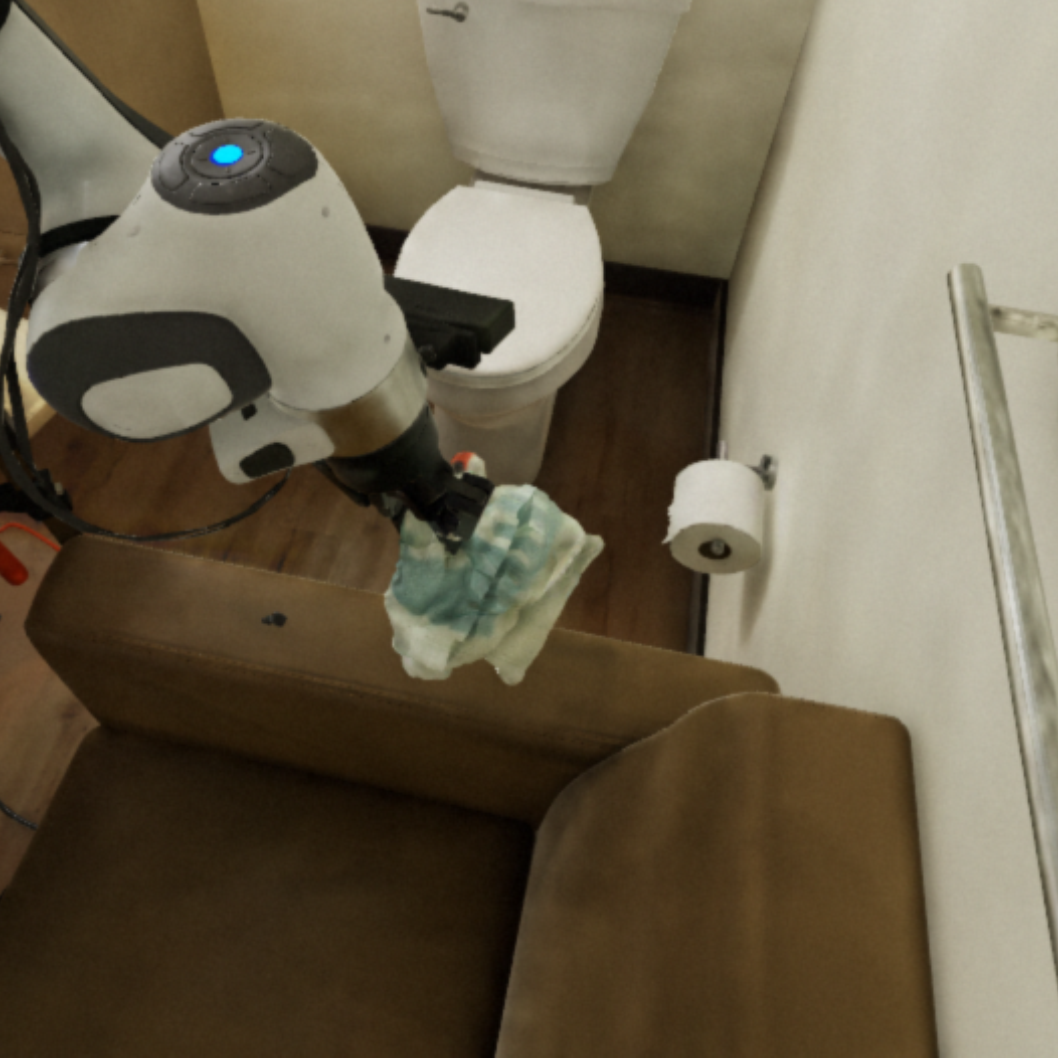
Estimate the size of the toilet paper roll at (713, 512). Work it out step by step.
Real size: about 15.0 cm
Edge pixels: (711, 573), (715, 460)
Size in the image = sqrt((715 - 711)^2 + (573 - 460)^2) = 113 px
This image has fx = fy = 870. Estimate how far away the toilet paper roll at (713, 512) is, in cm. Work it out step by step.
Depth = focal length * real size / size in the image = 870 * 15.0 / 113 = 115.5 cm
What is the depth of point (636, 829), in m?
0.650
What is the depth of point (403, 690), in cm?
76.2
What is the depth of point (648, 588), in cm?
164.2
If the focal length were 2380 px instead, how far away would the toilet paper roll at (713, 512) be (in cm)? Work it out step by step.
Depth = focal length * real size / size in the image = 2380 * 15.0 / 113 = 315.9 cm
